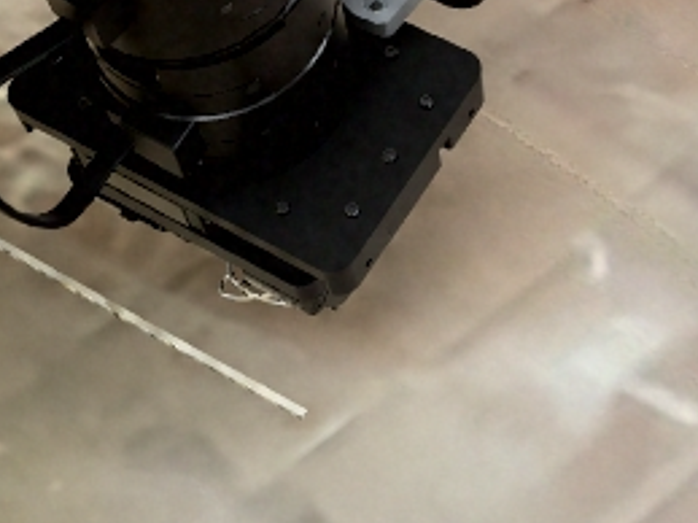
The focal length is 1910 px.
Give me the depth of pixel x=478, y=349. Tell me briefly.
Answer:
0.575 m.
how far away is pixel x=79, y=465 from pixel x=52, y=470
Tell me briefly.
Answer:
Looks like 0.008 m.
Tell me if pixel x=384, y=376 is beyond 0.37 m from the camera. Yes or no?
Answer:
yes
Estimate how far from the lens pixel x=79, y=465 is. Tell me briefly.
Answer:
Approximately 0.534 m.
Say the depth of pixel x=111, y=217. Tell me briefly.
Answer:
Looks like 0.601 m.
